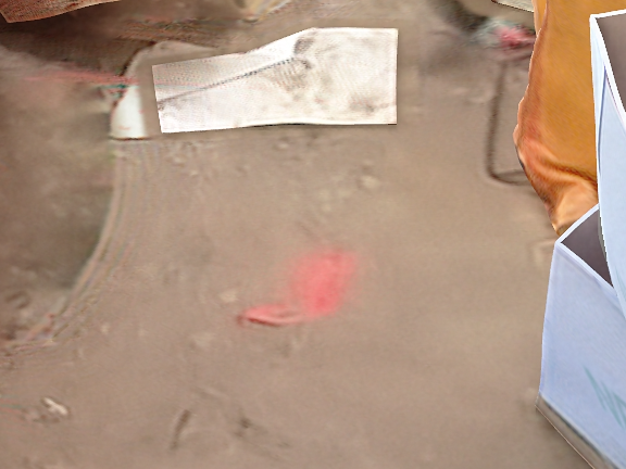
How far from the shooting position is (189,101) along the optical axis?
2.223 m

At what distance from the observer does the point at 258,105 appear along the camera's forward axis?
87.35 inches

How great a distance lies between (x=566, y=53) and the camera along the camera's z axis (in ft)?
6.423

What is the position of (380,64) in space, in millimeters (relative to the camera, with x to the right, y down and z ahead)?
(85, -214, 2255)

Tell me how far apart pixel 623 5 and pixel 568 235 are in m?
0.307

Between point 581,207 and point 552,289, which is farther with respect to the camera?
point 581,207

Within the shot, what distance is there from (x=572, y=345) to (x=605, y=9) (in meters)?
0.363

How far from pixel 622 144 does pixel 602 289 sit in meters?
0.279

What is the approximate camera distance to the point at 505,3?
90.82 inches

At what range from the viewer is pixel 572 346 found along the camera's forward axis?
180.9 cm

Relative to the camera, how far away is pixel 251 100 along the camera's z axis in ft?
7.296

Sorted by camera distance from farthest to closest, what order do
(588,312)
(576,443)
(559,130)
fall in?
(559,130), (576,443), (588,312)

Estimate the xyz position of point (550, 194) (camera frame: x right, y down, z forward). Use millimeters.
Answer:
(276, -46, 2091)

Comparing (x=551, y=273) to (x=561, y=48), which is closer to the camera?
(x=551, y=273)

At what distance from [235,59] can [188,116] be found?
0.108 metres

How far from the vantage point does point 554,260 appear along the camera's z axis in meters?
1.729

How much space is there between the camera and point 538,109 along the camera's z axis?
2045mm

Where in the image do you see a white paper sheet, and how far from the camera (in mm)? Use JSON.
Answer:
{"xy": [282, 75], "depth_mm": 2246}
